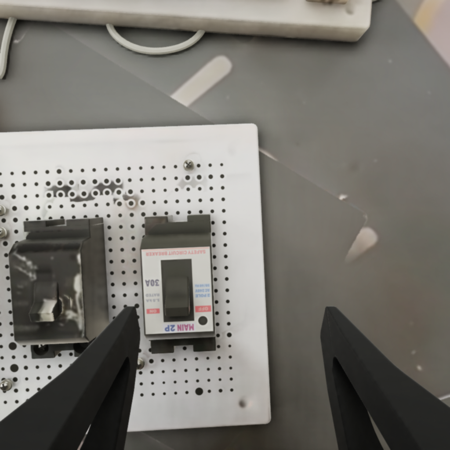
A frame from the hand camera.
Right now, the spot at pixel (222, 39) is sixteen centimetres from the gripper tips.
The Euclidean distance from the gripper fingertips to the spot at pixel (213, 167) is ten centimetres.
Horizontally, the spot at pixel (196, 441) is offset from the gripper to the left.
